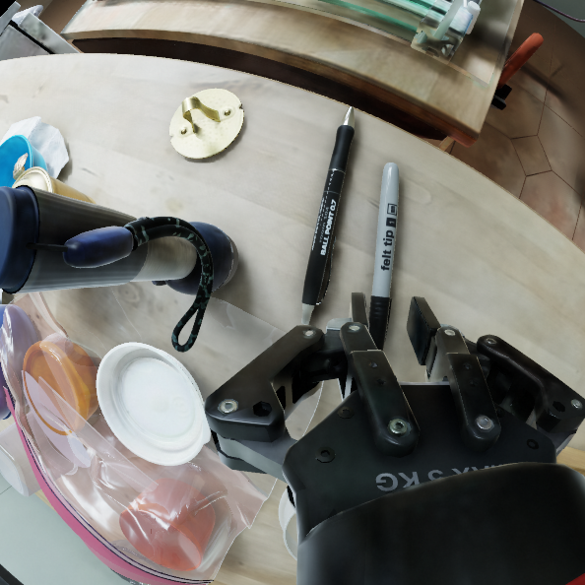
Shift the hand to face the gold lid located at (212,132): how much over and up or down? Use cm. Left 11.3 cm; up 10.8 cm
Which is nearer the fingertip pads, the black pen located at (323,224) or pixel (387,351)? Pixel (387,351)
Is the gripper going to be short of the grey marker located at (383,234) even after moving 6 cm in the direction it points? No
